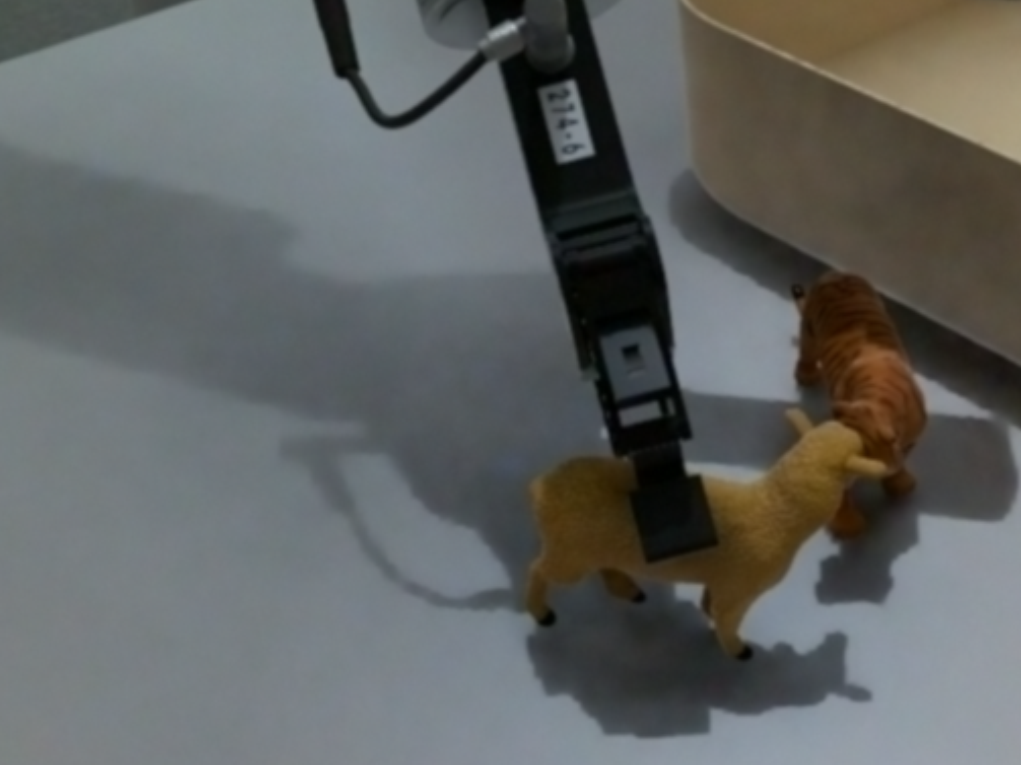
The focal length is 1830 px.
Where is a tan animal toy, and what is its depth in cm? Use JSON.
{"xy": [764, 544], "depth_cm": 44.7}
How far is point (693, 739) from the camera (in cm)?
46.0
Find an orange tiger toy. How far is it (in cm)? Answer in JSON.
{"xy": [886, 414], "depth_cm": 48.5}
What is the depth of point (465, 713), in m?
0.467
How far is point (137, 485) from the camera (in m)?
0.540
